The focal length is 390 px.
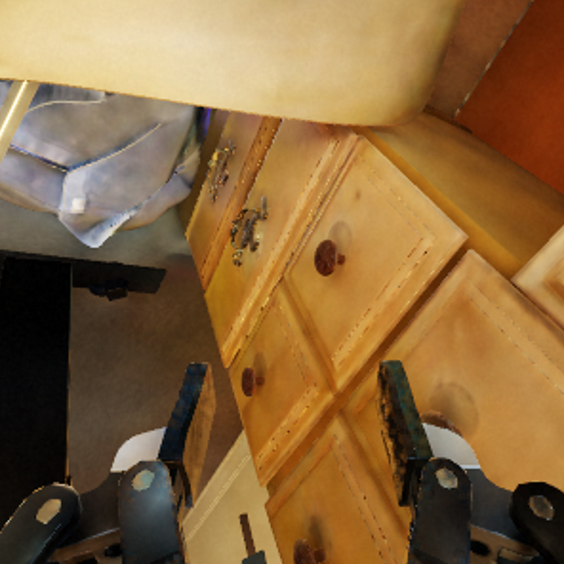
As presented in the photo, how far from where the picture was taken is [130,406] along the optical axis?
1.318m

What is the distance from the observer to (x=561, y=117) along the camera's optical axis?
0.666 metres

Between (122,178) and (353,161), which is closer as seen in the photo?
(353,161)

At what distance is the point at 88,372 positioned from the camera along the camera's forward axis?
113.0cm

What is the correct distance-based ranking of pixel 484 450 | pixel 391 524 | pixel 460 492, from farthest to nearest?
1. pixel 391 524
2. pixel 484 450
3. pixel 460 492

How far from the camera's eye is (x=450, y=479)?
95 mm

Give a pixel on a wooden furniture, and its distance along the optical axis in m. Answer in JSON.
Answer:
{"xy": [286, 372], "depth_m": 0.412}

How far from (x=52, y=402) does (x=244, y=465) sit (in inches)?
52.54

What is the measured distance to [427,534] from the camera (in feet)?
0.278

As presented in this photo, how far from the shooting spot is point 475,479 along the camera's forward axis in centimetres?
10.0

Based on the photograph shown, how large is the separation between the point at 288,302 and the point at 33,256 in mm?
563

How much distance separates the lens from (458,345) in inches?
9.67

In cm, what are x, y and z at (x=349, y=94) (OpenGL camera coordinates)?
(5.8, 16.0, -31.9)

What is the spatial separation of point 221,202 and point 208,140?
171 millimetres

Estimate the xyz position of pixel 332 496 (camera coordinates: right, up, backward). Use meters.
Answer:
(0.044, -0.178, -0.340)

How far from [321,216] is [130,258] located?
644 millimetres

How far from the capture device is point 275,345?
1.429 feet

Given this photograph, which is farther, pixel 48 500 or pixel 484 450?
pixel 484 450
